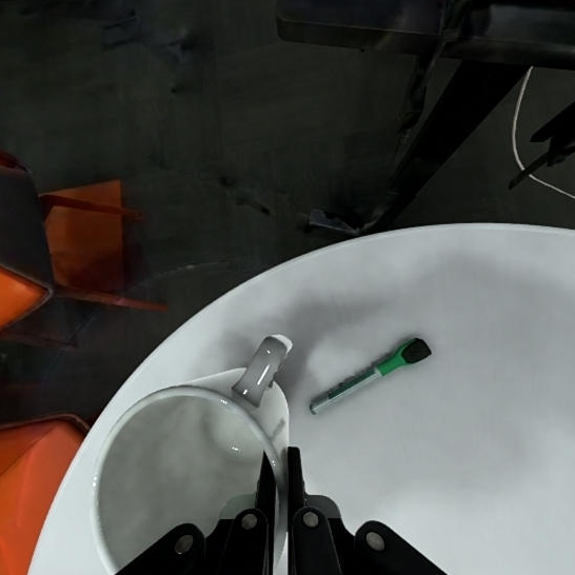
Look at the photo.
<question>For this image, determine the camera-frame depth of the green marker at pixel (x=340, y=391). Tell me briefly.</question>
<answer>Around 18.4 cm.</answer>
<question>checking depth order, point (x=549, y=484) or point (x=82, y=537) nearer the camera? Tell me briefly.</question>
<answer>Closer: point (x=549, y=484)</answer>
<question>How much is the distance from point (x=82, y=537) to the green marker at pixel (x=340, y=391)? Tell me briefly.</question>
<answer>Looks like 30.8 cm.</answer>
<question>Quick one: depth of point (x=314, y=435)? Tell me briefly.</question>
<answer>18.8 cm from the camera.</answer>
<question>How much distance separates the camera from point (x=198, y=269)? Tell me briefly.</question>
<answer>About 102.4 cm.</answer>
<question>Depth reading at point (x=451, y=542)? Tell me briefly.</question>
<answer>16.5 cm, roughly.</answer>
